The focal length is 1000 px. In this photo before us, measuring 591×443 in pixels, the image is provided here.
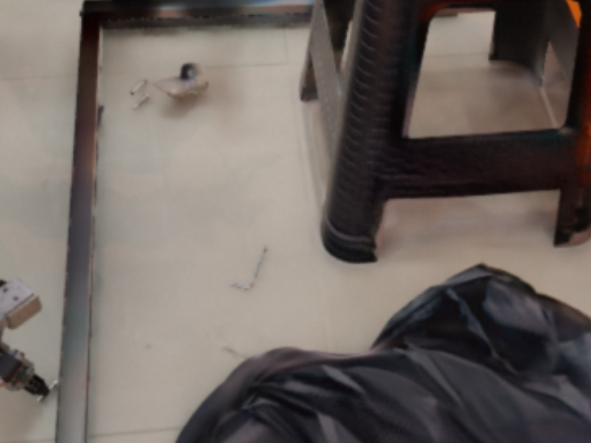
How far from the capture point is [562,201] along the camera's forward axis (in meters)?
1.265

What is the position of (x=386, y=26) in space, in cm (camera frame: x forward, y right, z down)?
(104.8, 9.6, -20.6)

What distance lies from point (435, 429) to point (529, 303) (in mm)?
186

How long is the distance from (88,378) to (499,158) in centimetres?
55.0

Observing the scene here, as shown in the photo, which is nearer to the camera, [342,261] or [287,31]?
[342,261]

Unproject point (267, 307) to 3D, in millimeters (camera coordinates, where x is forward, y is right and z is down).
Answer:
(1268, -35, 108)

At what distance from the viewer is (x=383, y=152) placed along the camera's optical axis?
117.2 centimetres

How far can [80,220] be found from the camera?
1291 millimetres

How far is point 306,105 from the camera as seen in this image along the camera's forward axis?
1.494 metres

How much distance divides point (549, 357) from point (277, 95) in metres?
0.592

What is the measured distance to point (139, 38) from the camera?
5.198 feet

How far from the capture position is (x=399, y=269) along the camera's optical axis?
1305 mm

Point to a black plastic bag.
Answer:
[529, 368]

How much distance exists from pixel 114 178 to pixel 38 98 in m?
0.205

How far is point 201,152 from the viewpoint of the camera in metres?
1.433

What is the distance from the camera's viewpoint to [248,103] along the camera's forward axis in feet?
4.905

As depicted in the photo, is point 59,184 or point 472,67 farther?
point 472,67

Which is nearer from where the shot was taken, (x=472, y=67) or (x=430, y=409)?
(x=430, y=409)
